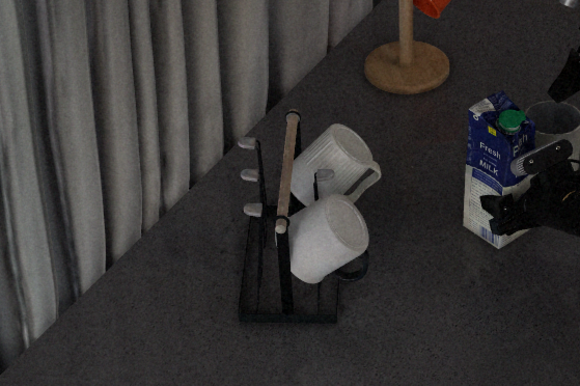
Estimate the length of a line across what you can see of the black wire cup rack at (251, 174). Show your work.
True size ≈ 28.5 cm
Edge pixels: (288, 111), (288, 322)
Size in the image = 322 - 111 = 211 px
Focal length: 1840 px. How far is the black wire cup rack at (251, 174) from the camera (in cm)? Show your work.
Distance from the camera = focal length * true size / size in the image = 1840 * 28.5 / 211 = 248.5 cm
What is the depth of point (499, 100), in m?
2.444
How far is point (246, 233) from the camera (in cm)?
255.4
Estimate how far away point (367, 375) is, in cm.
231.5
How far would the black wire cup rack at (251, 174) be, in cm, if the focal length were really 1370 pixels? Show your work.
Distance from the camera = focal length * true size / size in the image = 1370 * 28.5 / 211 = 185.0 cm
